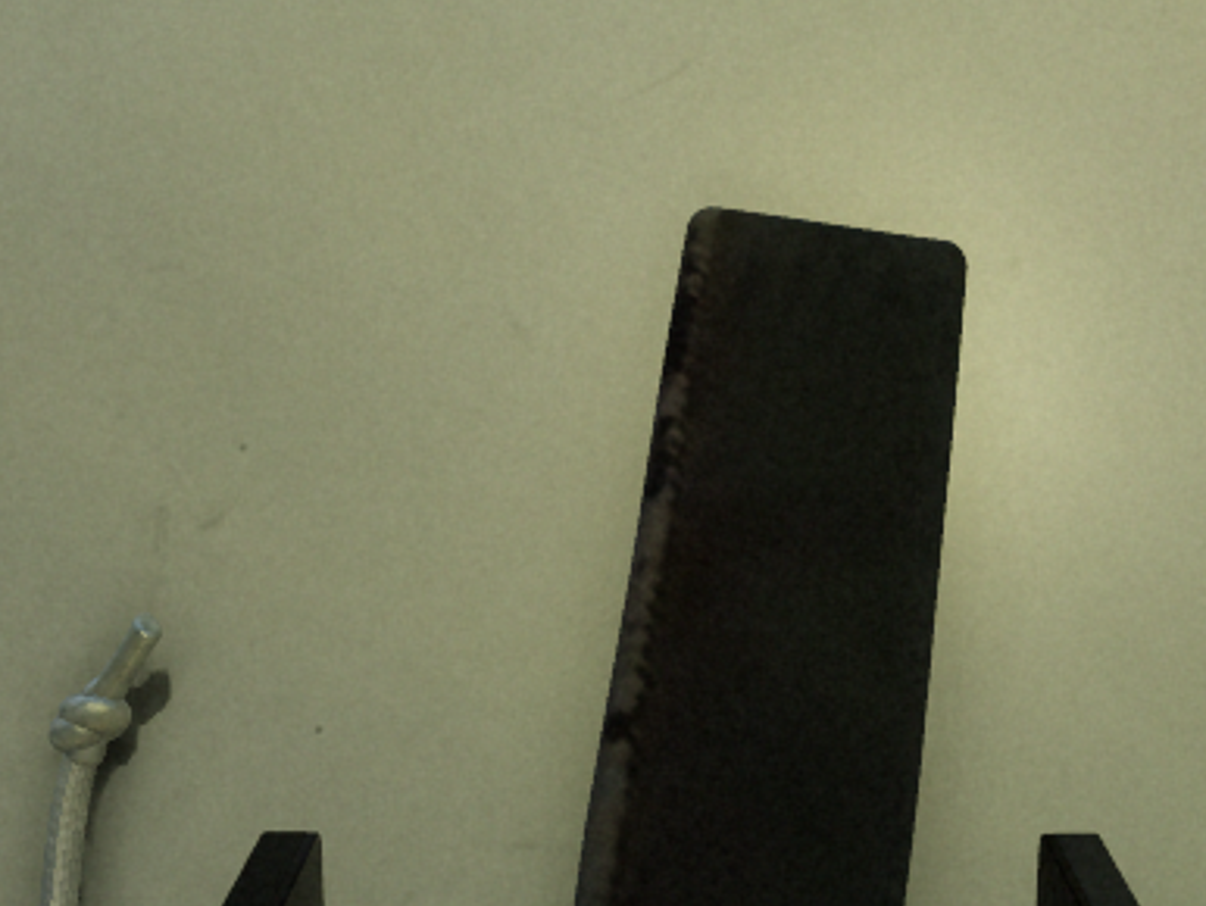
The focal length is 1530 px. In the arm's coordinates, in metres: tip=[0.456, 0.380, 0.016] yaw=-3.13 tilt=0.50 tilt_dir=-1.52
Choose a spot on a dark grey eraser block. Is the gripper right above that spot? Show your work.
Dark grey eraser block: at (707, 873)
Spot straight below the gripper: (687, 864)
Gap right in the image: about 0.003 m
Gap up in the image: about -0.001 m
Image right, in the arm's axes = (cos(yaw), sin(yaw)) = (cos(-3.13), sin(-3.13)) = (-1.000, -0.012)
Image up, in the arm's axes = (-sin(yaw), cos(yaw)) = (0.012, -1.000)
Move = gap right * image right + gap up * image up = 0.003 * (-1.000, -0.012) + (-0.001) * (0.012, -1.000) = (-0.003, 0.001) m
New position = tip + move = (0.456, 0.380) + (-0.003, 0.001) = (0.453, 0.381) m
Length of the move = sqrt((-0.003)^2 + 0.001^2) = 0.003 m
Lined up (within 0.02 m)? 0.003 < 0.02, so yes
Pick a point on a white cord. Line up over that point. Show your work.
White cord: at (98, 707)
Spot straight below the gripper: (687, 864)
Gap right in the image: about -0.097 m
Gap up in the image: about 0.024 m
Image right, in the arm's axes = (cos(yaw), sin(yaw)) = (cos(-3.13), sin(-3.13)) = (-1.000, -0.012)
Image up, in the arm's axes = (-sin(yaw), cos(yaw)) = (0.012, -1.000)
Move = gap right * image right + gap up * image up = -0.097 * (-1.000, -0.012) + 0.024 * (0.012, -1.000) = (0.097, -0.023) m
New position = tip + move = (0.456, 0.380) + (0.097, -0.023) = (0.553, 0.357) m
Length of the move = sqrt(0.097^2 + (-0.023)^2) = 0.100 m
Lined up before the move (within 0.02 m)? 0.100 >= 0.02, so no
